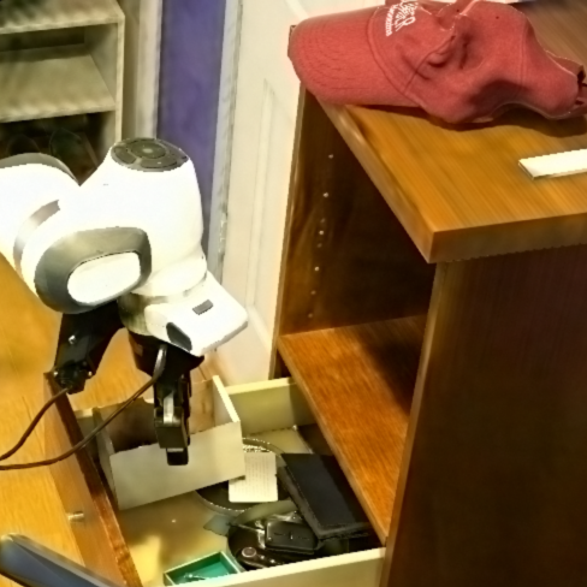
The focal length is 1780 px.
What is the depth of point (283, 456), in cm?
195.1
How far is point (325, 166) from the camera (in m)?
1.861
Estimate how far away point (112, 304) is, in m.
1.713
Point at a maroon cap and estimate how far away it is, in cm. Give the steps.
Position in the image: (386, 48)
Opposite edges: (291, 61), (576, 61)
Size in the image = 576 − 291 = 285 px
Physical size ≈ 26.3 cm
Distance from the camera = focal length × physical size / size in the image = 1780 × 26.3 / 285 = 164.3 cm
